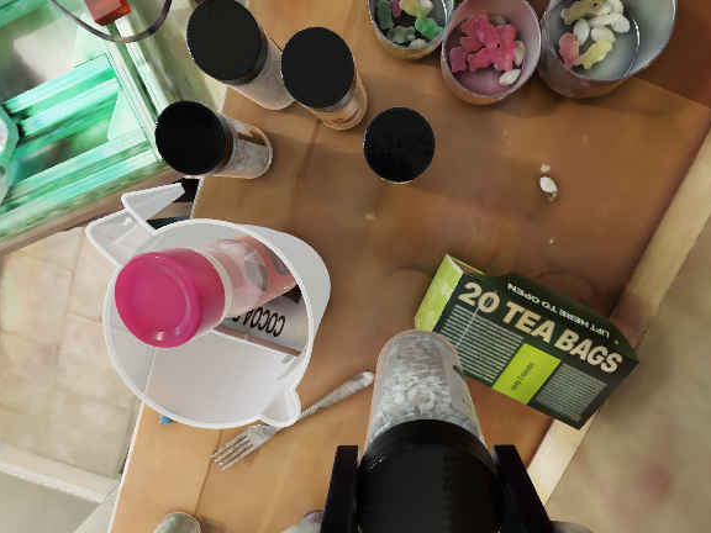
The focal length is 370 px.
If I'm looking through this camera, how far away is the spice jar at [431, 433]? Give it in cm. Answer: Seen from the camera, the spice jar at [431, 433] lies at a depth of 10.7 centimeters.
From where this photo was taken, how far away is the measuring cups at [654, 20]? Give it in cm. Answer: The range from the camera to the measuring cups at [654, 20] is 24.2 centimeters.
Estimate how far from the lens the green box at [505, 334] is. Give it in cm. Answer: The green box at [505, 334] lies at roughly 24.3 centimeters from the camera.
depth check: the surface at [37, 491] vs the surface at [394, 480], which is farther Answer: Between the surface at [37, 491] and the surface at [394, 480], the one lying at greater depth is the surface at [37, 491].
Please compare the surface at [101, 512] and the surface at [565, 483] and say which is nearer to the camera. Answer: In the depth comparison of the surface at [101, 512] and the surface at [565, 483], the closer one is the surface at [565, 483].
